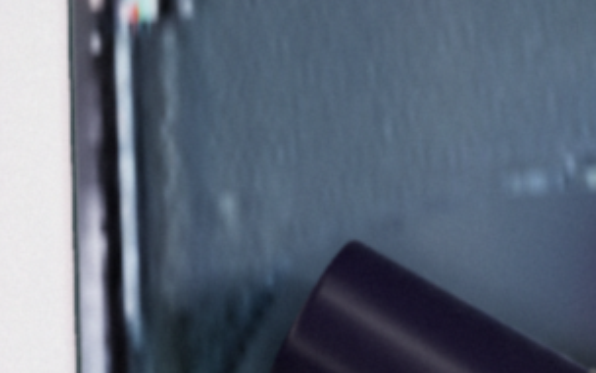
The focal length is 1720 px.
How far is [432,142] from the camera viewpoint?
0.634 m

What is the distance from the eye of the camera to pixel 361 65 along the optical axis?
2.111 ft

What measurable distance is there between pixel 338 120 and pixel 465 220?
60mm

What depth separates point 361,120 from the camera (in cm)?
63.7

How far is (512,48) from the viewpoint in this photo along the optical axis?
2.111 ft

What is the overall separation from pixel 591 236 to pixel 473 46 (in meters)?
0.084

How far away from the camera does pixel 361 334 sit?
1.805ft

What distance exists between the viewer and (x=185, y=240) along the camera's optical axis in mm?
626

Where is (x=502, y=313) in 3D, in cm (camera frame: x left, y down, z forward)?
(-7.3, 4.5, 61.4)

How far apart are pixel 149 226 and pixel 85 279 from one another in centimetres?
3.1

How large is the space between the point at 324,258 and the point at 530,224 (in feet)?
0.247

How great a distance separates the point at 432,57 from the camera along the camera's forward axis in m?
0.643

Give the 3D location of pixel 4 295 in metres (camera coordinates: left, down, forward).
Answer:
(0.106, 0.039, 0.615)

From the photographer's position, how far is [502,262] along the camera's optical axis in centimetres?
62.0
